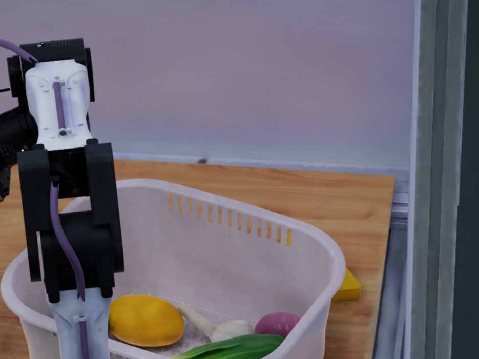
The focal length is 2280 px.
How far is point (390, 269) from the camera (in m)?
2.826
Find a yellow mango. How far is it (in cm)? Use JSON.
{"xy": [152, 315], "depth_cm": 261.6}
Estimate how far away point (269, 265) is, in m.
2.624
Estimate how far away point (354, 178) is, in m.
2.903
